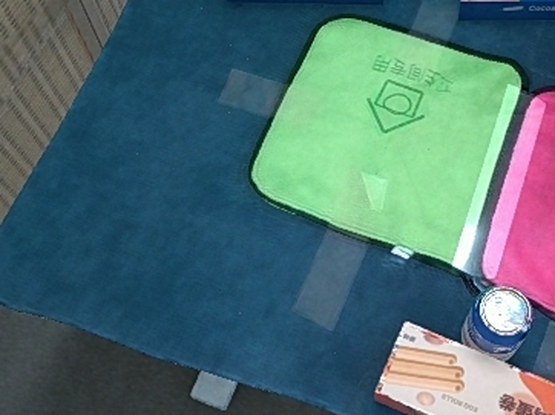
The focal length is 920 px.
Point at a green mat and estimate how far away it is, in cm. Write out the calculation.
Location: (451, 103)
Opposite edges: (262, 197), (497, 115)
Span in pixels = sqrt((497 - 262)**2 + (197 - 115)**2) = 249 px
Physical span ~ 31.3 cm
Distance = focal length * physical span / span in pixels = 920 * 31.3 / 249 = 115.6 cm
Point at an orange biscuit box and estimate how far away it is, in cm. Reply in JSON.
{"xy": [499, 412], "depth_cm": 96.4}
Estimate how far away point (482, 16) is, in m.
1.21
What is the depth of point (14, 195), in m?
1.77
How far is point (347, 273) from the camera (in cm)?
107.7
